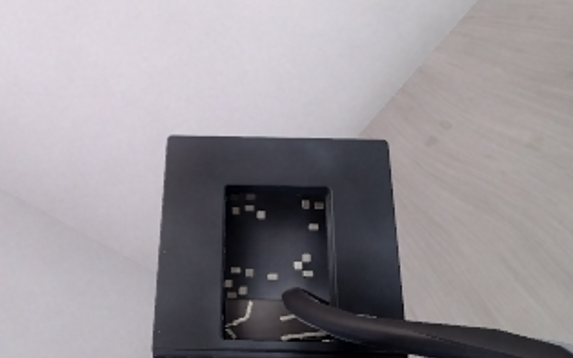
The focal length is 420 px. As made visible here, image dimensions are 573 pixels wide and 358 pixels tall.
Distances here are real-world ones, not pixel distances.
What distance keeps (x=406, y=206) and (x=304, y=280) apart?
0.638 meters

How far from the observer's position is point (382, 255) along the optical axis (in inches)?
3.32

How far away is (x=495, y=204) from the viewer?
0.560 m

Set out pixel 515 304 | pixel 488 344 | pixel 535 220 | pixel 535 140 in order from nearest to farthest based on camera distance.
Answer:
pixel 488 344, pixel 515 304, pixel 535 220, pixel 535 140

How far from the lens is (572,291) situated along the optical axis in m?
0.422

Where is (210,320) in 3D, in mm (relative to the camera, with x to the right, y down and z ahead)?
(-15, 27, 75)

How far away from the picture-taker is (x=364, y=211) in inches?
3.44

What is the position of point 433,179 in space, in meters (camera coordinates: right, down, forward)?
(0.221, 0.006, 0.687)

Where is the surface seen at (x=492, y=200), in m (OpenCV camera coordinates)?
(0.254, 0.033, 0.568)

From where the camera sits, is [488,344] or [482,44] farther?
[482,44]

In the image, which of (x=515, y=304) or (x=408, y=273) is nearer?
(x=515, y=304)

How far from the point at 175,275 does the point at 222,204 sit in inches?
0.67

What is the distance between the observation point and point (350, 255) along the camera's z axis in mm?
83

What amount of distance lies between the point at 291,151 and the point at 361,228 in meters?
0.021

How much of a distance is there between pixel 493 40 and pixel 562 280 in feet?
1.605

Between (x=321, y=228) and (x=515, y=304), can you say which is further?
(x=515, y=304)

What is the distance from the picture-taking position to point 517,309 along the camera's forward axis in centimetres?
45.0

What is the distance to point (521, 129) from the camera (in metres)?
0.606

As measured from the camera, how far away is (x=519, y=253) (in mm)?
490

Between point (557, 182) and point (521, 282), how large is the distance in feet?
0.413

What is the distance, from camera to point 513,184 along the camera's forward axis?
55.7cm

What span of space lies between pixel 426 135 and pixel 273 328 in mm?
742

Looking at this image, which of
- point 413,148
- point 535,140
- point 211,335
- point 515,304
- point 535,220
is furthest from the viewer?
point 413,148
